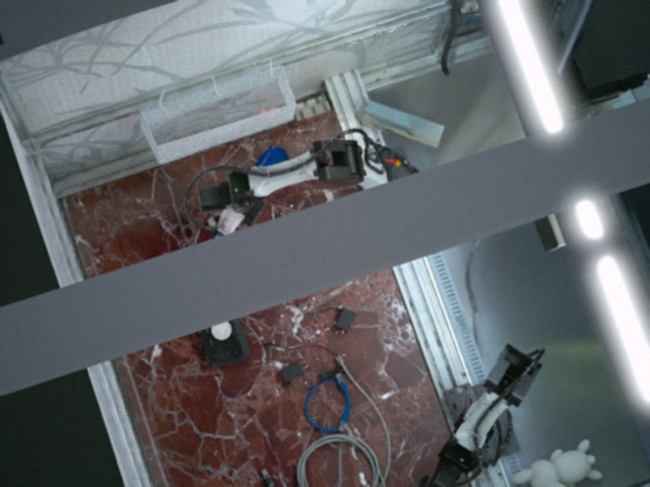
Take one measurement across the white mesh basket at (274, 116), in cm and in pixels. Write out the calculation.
Actual span ≈ 35.5 cm
Opposite edges: (143, 133), (289, 84)
Span in pixels = √((289 - 143)² + (133 - 84)²) = 154 px
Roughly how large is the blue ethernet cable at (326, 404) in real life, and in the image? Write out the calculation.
Actual span ≈ 12.7 cm
Opposite edges: (324, 379), (330, 432)
Span in pixels = √((330 - 324)² + (432 - 379)²) = 53 px
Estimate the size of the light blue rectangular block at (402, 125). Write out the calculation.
Actual span ≈ 19.6 cm
Opposite edges: (364, 112), (440, 138)
Span in pixels = √((440 - 364)² + (138 - 112)²) = 80 px
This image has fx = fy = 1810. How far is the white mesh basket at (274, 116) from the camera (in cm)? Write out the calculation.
Depth = focal length × actual span / span in pixels = 1810 × 35.5 / 154 = 417.2 cm
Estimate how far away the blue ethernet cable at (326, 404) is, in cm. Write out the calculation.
Depth = focal length × actual span / span in pixels = 1810 × 12.7 / 53 = 433.7 cm
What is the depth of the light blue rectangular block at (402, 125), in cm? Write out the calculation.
Depth = focal length × actual span / span in pixels = 1810 × 19.6 / 80 = 443.4 cm
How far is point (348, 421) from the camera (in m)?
4.32
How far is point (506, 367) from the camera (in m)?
3.97
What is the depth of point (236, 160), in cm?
443.2
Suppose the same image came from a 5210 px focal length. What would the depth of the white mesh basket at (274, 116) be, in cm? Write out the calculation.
Depth = focal length × actual span / span in pixels = 5210 × 35.5 / 154 = 1201.0 cm
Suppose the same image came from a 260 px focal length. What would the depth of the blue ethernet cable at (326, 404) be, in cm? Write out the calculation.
Depth = focal length × actual span / span in pixels = 260 × 12.7 / 53 = 62.3 cm
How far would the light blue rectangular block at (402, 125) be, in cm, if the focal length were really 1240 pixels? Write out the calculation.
Depth = focal length × actual span / span in pixels = 1240 × 19.6 / 80 = 303.8 cm
